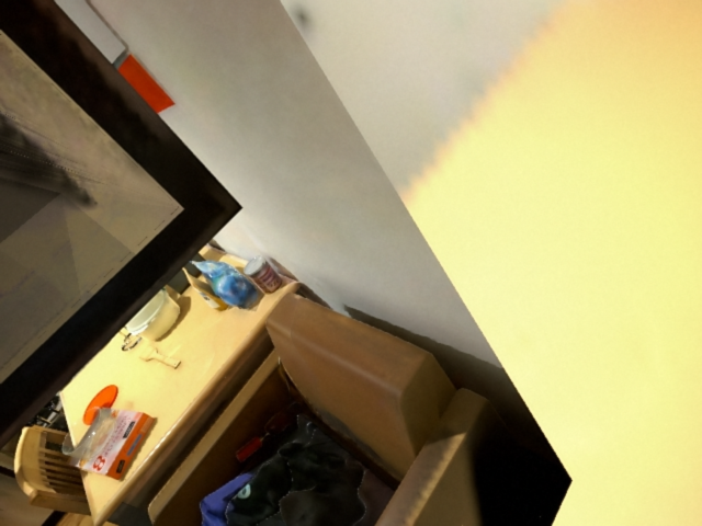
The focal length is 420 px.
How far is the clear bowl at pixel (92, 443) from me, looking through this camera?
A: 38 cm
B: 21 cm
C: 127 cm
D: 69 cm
C
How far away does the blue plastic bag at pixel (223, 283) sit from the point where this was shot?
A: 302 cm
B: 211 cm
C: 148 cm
C
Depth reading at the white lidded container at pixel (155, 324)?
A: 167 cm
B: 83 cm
A
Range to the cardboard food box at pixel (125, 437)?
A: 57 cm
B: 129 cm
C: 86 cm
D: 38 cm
B
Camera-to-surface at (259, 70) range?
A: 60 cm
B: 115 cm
A
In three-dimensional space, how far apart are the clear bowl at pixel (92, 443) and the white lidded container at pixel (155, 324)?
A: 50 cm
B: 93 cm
A
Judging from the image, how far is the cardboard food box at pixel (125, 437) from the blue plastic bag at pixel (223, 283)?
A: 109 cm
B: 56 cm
B
